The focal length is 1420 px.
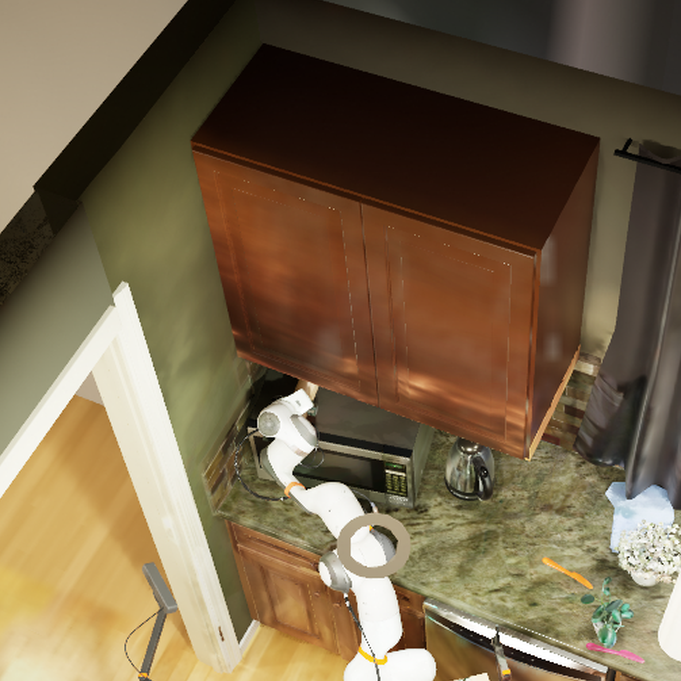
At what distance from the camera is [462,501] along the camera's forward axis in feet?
14.653

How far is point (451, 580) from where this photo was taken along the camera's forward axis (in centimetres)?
430.4

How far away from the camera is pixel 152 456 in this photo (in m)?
3.993

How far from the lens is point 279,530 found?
14.611 ft

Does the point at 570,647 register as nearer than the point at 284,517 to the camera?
Yes

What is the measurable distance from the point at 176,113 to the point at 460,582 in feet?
5.652

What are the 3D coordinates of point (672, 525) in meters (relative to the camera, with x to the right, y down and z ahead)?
(1.020, 0.571, 4.360)

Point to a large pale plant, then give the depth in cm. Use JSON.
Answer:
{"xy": [642, 561], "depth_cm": 407.7}

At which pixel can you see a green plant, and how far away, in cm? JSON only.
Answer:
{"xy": [603, 616], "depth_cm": 408.6}

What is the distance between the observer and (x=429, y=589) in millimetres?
4291

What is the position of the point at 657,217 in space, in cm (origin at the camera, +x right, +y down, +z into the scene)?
(77.9, -30.3, 348.5)

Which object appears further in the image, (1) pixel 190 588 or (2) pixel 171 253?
(1) pixel 190 588

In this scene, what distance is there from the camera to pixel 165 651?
5.227m

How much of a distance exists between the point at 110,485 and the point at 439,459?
1681 millimetres

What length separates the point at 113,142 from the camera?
128.47 inches

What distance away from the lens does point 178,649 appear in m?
5.230

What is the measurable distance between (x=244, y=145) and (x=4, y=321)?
81.3 cm

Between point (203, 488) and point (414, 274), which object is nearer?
point (414, 274)

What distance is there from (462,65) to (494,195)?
35.6 centimetres
